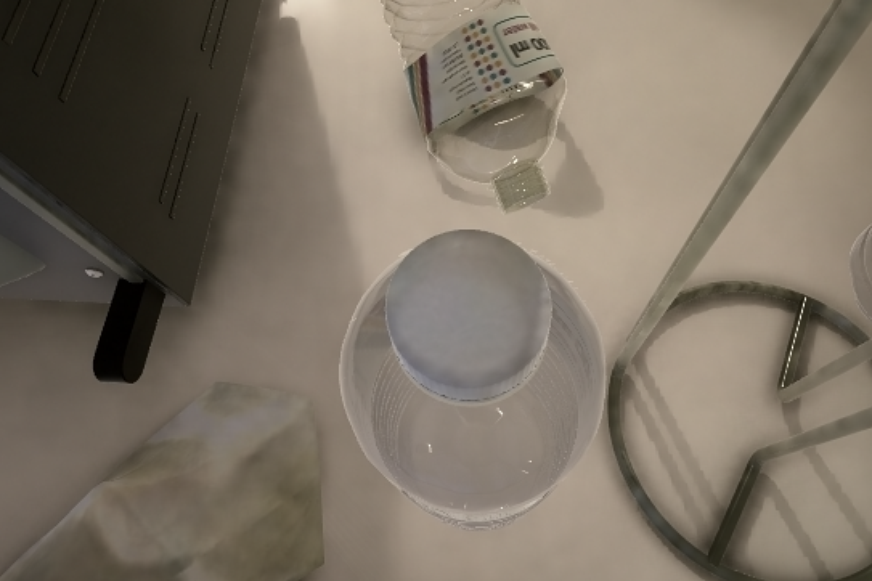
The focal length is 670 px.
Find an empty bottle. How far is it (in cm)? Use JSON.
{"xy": [484, 77], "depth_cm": 33.0}
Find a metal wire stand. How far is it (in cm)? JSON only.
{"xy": [776, 119], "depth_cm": 12.5}
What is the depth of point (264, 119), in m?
0.38
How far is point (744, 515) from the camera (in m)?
0.27
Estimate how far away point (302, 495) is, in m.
0.29
